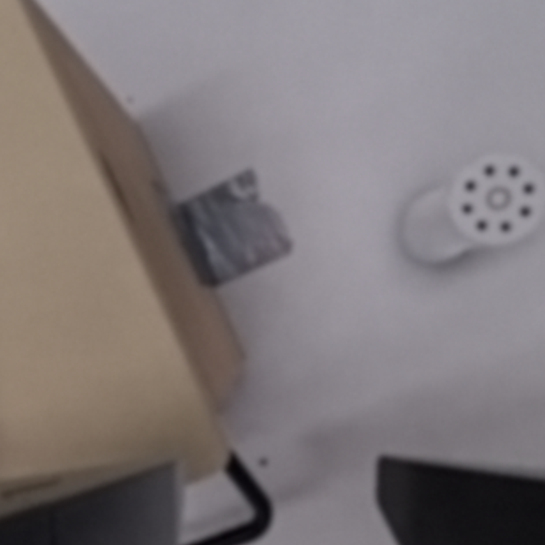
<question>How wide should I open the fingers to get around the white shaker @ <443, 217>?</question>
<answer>Around 3 cm.</answer>
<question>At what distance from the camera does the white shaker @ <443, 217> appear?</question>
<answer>Around 14 cm.</answer>
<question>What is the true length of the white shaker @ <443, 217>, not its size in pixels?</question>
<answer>Around 6 cm.</answer>
